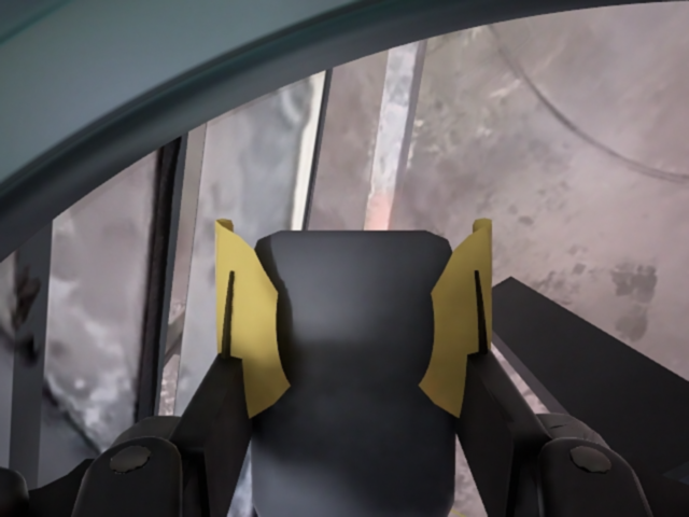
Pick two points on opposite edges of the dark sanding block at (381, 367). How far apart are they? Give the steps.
True size ≈ 4.7 cm
Edges: (243, 367), (465, 367)
Apparent size = 465 − 243 = 222 px
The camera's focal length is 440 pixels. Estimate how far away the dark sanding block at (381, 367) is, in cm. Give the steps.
Distance = focal length × true size / apparent size = 440 × 4.7 / 222 = 9.3 cm
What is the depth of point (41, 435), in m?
0.24
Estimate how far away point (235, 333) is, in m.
0.09
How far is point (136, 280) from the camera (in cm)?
22.2
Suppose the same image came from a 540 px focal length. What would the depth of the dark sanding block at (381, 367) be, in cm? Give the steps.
Distance = focal length × true size / apparent size = 540 × 4.7 / 222 = 11.4 cm
